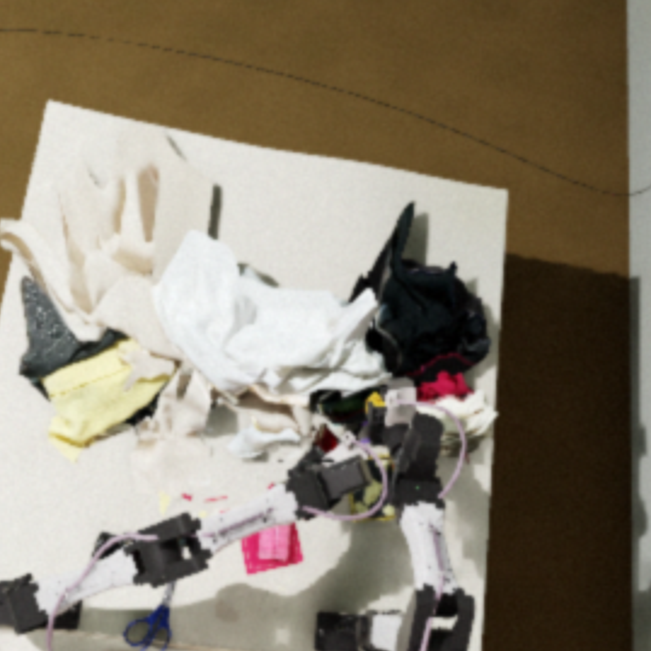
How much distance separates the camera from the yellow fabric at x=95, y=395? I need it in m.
1.87
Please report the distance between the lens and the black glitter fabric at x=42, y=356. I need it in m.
1.84
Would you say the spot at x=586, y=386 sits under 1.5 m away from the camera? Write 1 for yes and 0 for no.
0
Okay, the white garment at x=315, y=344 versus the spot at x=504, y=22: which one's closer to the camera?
white garment at x=315, y=344
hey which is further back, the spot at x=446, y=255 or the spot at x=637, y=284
spot at x=637, y=284
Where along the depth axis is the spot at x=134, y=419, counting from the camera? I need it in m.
1.93
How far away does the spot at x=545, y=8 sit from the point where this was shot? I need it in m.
3.17
